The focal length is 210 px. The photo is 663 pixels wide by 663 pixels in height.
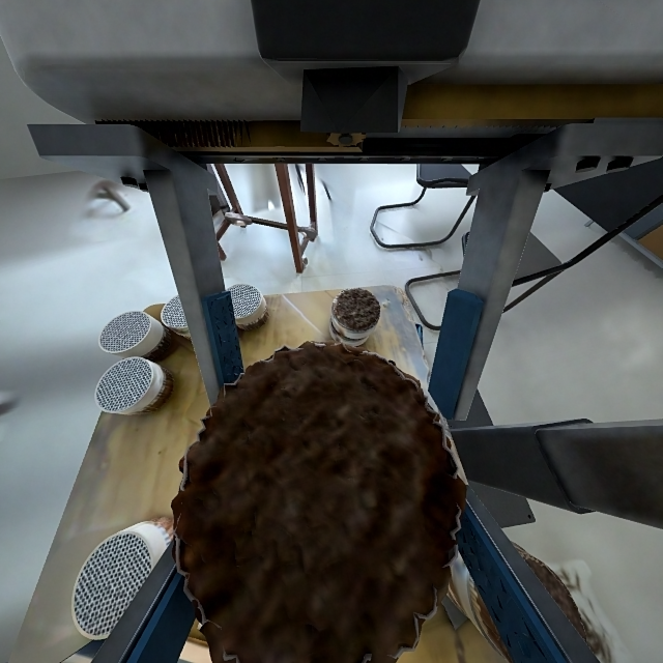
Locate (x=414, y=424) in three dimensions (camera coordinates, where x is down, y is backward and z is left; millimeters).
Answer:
(33, -73, -30)

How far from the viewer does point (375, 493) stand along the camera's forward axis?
0.208 feet

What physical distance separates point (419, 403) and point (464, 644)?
47.2 centimetres

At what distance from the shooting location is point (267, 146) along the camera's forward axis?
0.062 meters

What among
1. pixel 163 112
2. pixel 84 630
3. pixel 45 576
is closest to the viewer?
pixel 163 112

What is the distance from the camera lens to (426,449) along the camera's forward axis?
7.0cm

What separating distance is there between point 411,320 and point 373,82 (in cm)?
52.7

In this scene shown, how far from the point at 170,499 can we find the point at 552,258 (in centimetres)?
182.7

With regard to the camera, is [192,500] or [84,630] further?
[84,630]

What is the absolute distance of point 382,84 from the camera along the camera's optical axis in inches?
1.04

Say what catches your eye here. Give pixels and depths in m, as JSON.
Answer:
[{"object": "tubular chair", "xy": [433, 177], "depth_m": 1.507}]

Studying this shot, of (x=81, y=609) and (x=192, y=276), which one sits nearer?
(x=192, y=276)

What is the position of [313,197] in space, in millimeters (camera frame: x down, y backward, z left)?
(-1054, -1625, 142)

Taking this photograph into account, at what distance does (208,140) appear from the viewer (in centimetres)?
6.1

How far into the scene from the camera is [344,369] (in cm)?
8.3

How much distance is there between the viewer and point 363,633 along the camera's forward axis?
51mm

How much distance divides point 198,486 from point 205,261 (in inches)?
2.95

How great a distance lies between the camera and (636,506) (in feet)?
0.938
